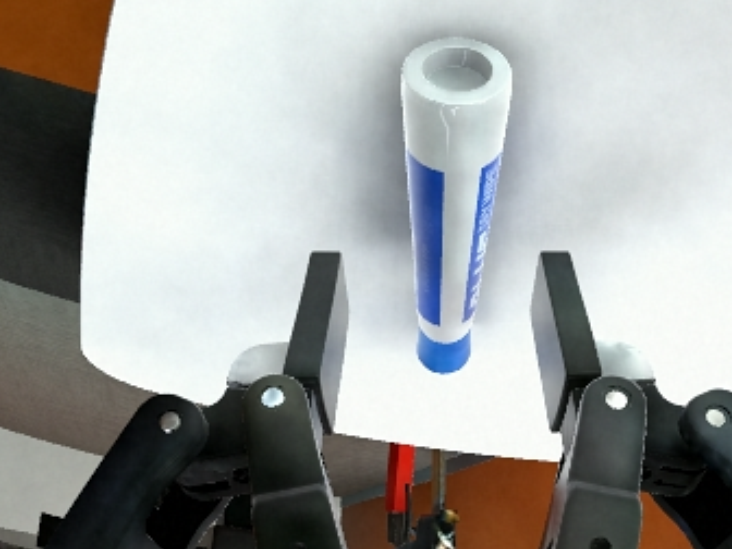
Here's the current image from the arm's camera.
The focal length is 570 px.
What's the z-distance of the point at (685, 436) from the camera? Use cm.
8.7 cm.
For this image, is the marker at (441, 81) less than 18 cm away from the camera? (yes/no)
Yes.
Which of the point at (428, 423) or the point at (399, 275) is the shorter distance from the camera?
The point at (399, 275).
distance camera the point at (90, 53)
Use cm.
84.6 cm.
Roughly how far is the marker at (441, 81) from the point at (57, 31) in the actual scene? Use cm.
96.0 cm.
